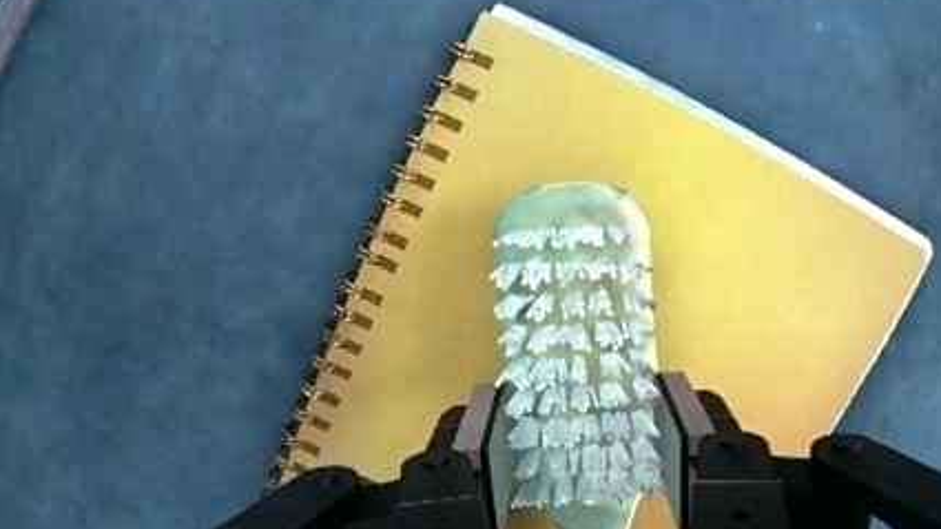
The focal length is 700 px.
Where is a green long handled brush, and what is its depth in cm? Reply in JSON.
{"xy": [567, 388], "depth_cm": 15.4}
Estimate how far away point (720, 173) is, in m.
0.187
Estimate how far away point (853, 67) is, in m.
0.190
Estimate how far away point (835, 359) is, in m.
0.200
